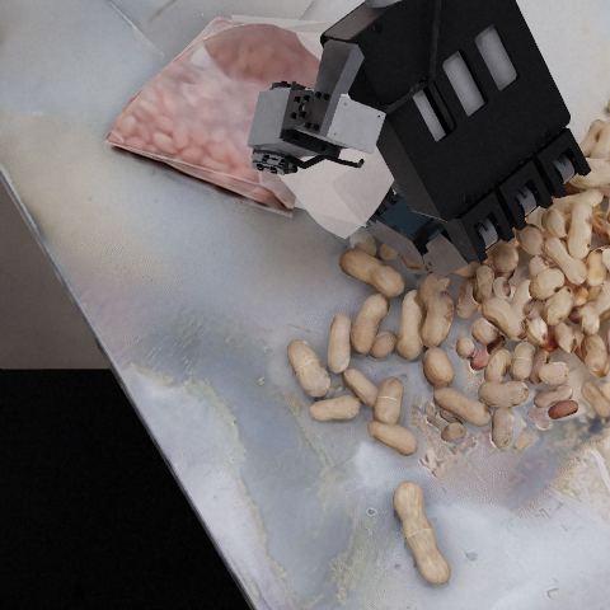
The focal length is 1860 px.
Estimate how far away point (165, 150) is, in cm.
118.1
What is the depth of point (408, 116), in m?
1.000
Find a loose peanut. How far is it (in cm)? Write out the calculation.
Position in the image: (397, 437)
Opposite edges: (370, 421), (416, 449)
Apparent span = √((416 − 370)² + (449 − 421)²) = 54 px
True span ≈ 3.3 cm
Depth = focal length × true span ÷ apparent span = 1860 × 3.3 ÷ 54 = 113.7 cm
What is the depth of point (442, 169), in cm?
101.9
